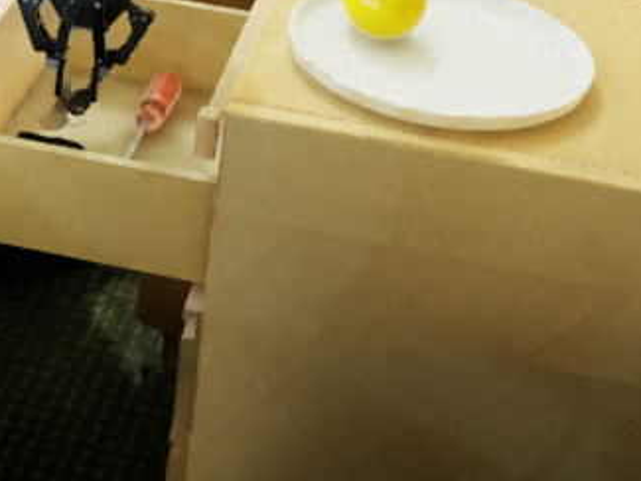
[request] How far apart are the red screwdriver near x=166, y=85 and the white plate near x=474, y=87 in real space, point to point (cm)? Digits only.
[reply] 39.7
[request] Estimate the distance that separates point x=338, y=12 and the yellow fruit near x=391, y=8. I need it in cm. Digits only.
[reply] 8.4
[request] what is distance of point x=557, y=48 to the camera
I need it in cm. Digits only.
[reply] 118.0
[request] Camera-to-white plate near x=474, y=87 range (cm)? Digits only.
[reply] 110.4
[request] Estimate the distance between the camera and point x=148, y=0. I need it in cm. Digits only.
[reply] 137.3
